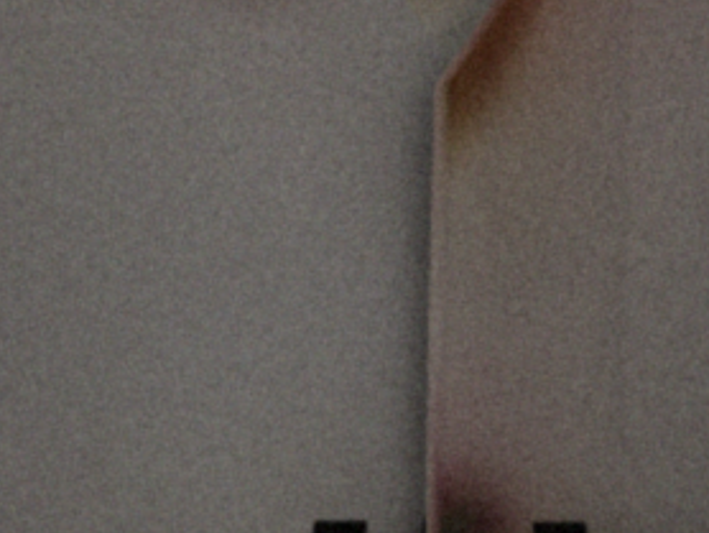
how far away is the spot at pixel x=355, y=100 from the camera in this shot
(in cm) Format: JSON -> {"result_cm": 17.3}
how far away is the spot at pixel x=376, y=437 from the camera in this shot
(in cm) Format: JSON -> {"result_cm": 17.9}
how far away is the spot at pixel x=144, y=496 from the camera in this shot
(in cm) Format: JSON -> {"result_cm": 18.1}
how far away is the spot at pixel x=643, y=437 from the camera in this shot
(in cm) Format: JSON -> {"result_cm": 16.7}
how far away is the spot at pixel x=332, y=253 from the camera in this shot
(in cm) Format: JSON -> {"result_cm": 17.6}
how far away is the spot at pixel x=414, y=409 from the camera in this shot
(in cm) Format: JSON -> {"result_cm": 17.9}
